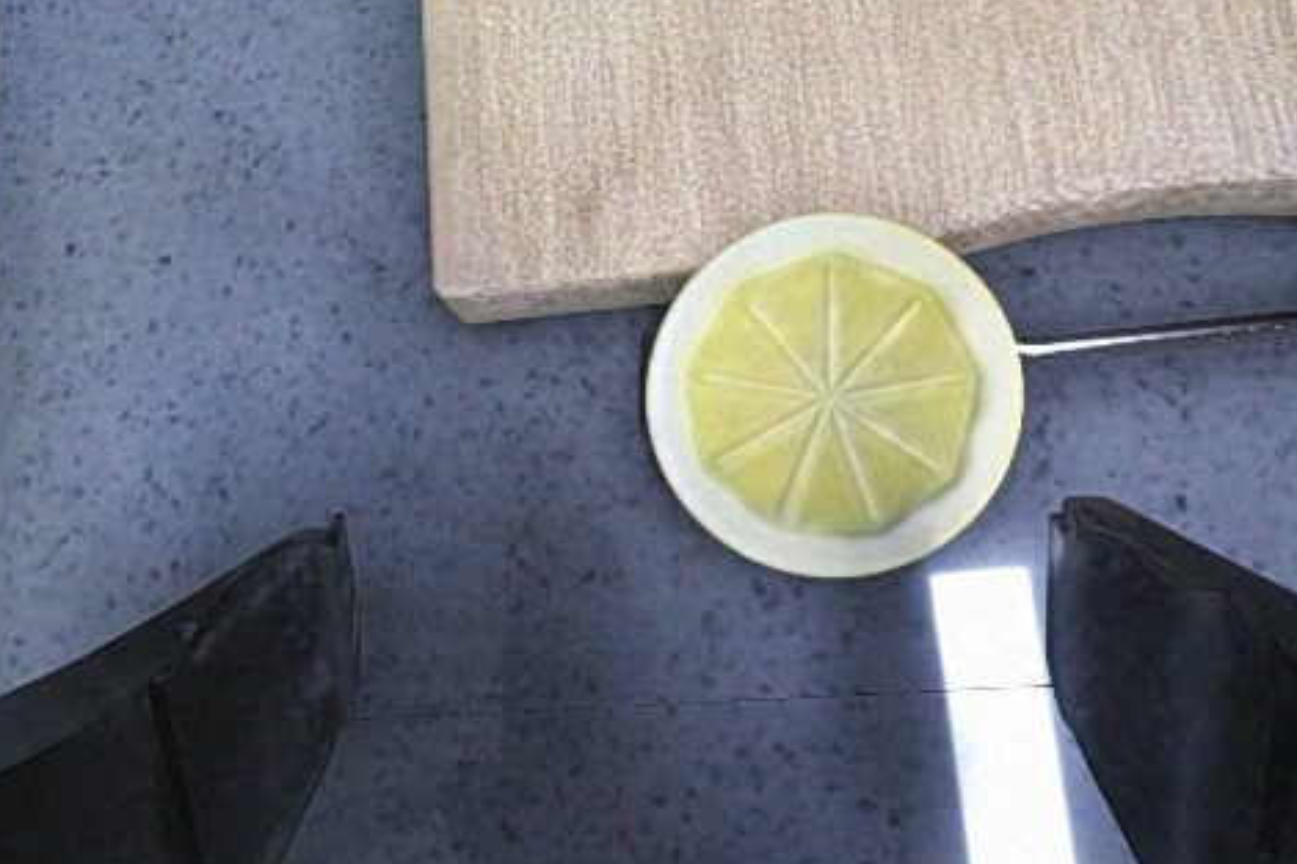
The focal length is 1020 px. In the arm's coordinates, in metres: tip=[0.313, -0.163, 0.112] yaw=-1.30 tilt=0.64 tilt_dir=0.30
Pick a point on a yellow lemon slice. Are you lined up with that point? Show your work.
Yellow lemon slice: at (912, 409)
Spot straight below the gripper: (713, 597)
Error right in the image ≈ 0.032 m
Error up in the image ≈ 0.026 m
Image right, in the arm's axes = (cos(yaw), sin(yaw)) = (cos(-1.30), sin(-1.30)) = (0.267, -0.964)
Image up, in the arm's axes = (-sin(yaw), cos(yaw)) = (0.964, 0.267)
Move = error right × image right + error up × image up = 0.032 × (0.267, -0.964) + 0.026 × (0.964, 0.267) = (0.034, -0.024) m
Goal = tip + move = (0.313, -0.163) + (0.034, -0.024) = (0.347, -0.187) m
Distance to move = √(0.034² + (-0.024)²) = 0.042 m
Lined up (within 0.02 m)? 0.042 ≥ 0.02, so no
